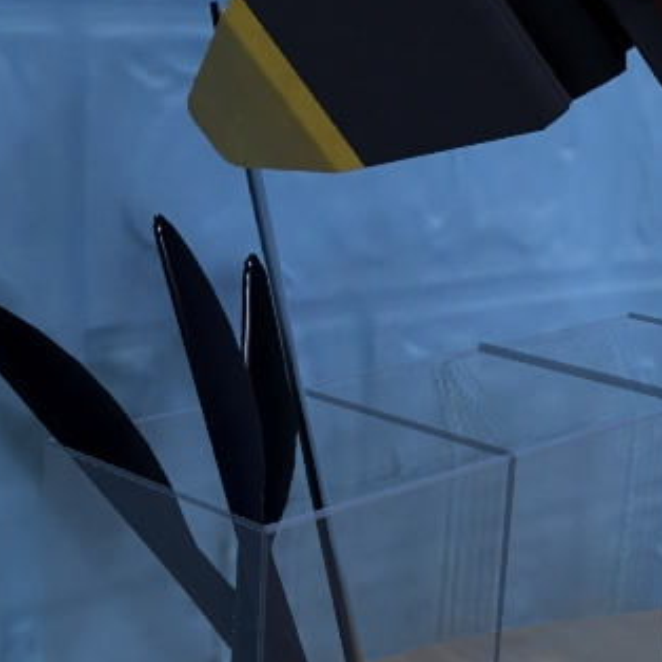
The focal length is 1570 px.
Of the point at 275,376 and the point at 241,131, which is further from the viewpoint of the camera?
the point at 275,376

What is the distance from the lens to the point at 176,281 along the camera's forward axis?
367mm

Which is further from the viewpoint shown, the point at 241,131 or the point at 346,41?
the point at 241,131

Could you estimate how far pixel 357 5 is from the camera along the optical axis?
0.255 metres

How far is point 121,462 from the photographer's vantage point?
0.339 metres

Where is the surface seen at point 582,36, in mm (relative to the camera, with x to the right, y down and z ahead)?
(41, -48, 255)

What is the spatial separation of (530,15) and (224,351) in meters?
0.138

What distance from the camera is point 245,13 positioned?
0.850 ft

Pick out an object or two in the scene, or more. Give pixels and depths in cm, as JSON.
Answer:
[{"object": "dark knife", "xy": [291, 359], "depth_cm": 31.4}]

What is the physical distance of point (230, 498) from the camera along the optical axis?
1.159 feet

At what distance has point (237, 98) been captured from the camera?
275mm

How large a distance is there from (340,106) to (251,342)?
0.409ft

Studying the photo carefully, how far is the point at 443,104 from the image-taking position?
0.258 metres

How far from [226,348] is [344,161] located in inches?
4.41

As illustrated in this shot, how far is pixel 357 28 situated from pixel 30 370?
4.51 inches

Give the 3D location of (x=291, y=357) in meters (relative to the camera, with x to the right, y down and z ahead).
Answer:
(-0.008, 0.005, 0.315)

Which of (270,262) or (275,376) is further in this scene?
(275,376)

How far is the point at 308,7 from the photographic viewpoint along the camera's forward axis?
0.842ft
